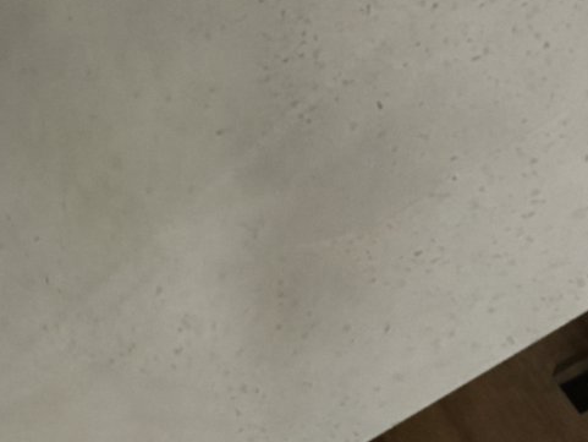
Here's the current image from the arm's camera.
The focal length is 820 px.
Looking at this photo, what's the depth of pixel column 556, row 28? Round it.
Estimated at 39 centimetres.
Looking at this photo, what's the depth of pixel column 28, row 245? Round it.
Estimated at 53 centimetres.
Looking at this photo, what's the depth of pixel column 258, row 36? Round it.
Estimated at 44 centimetres.
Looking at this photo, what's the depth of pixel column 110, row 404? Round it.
Estimated at 52 centimetres.
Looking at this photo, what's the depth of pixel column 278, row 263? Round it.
Estimated at 46 centimetres.
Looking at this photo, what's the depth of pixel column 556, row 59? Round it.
Estimated at 39 centimetres.
